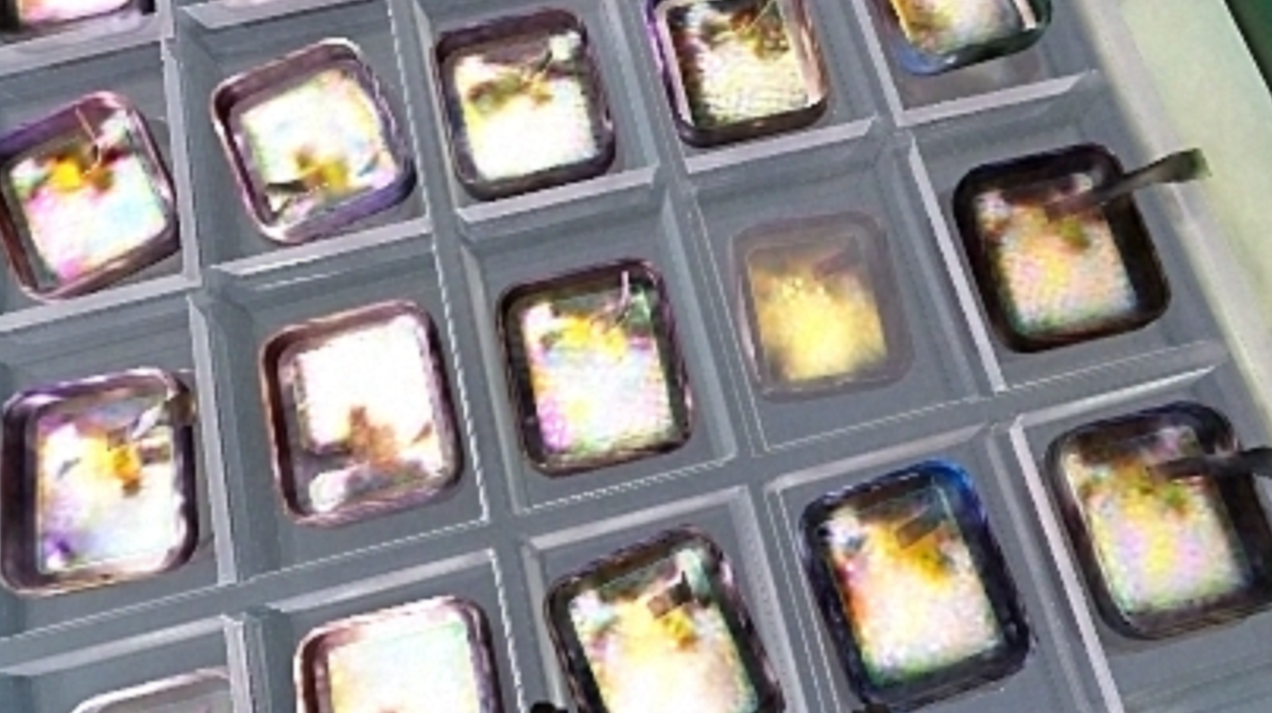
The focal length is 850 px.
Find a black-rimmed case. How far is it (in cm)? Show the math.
Location: (1033, 282)
Endpoints: (1072, 145), (1112, 337)
Span in the image = sqrt((1112 - 1072)**2 + (337 - 145)**2) = 196 px
Actual span ~ 4.8 cm
Distance from the camera = focal length * actual span / span in the image = 850 * 4.8 / 196 = 20.8 cm
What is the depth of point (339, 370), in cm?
19.6
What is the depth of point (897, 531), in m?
0.184
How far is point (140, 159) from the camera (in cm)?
21.1
